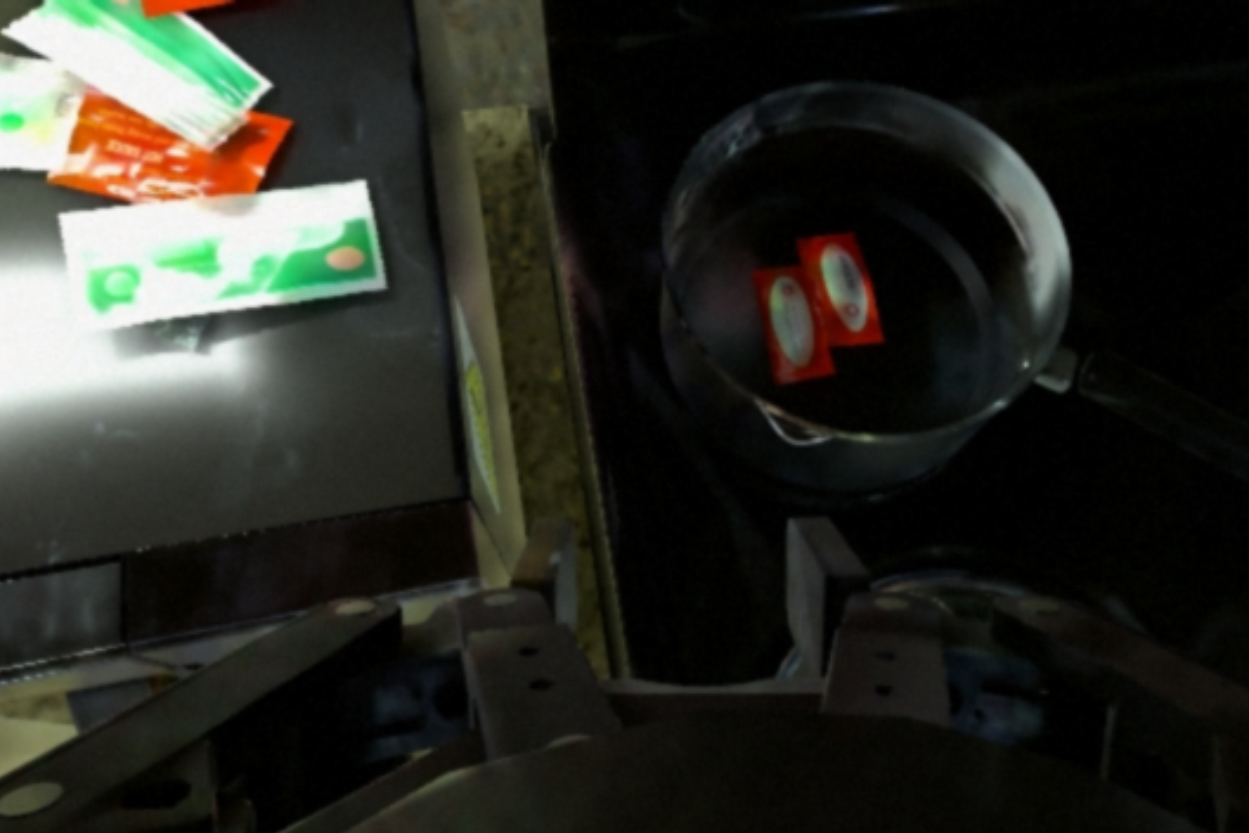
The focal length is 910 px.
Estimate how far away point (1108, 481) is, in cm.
52.0
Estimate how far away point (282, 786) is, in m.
0.10
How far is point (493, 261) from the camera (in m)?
0.62
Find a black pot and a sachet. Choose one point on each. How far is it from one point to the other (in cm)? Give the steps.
Black pot: at (779, 183), depth ~ 55.5 cm
Sachet: at (793, 360), depth ~ 51.9 cm
Gap in the image plane ~ 11.0 cm
Depth gap = 55.5 - 51.9 = 3.6 cm
Distance = sqrt(gap in the image plane**2 + depth gap**2) = sqrt(11.0**2 + 3.6**2) = 11.6 cm
